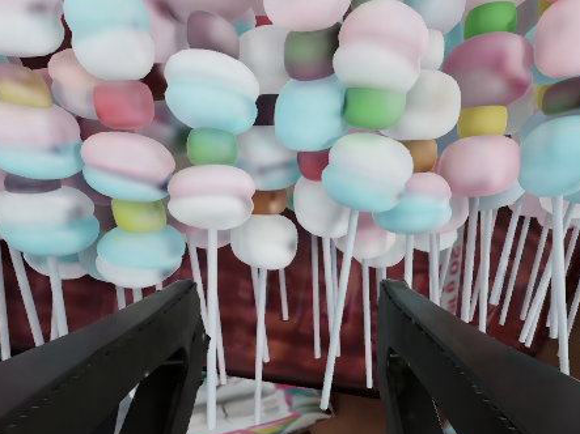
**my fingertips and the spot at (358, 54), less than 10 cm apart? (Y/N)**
Y

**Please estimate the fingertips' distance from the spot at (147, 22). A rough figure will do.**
Close to 10 cm.

